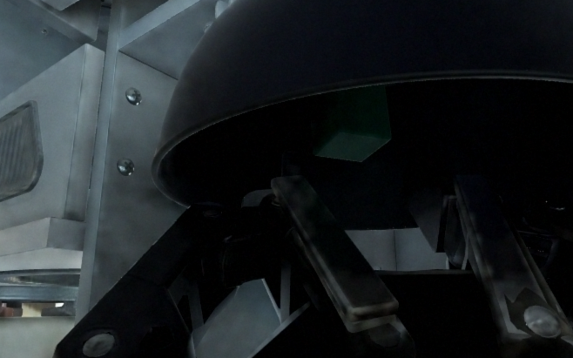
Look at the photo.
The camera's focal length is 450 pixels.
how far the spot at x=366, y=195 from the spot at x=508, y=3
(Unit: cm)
15.9 cm

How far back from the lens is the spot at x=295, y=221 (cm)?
10.1 cm

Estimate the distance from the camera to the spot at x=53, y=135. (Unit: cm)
19.3 cm

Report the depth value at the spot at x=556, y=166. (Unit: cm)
18.8 cm

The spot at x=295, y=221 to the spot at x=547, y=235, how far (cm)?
7.0 cm

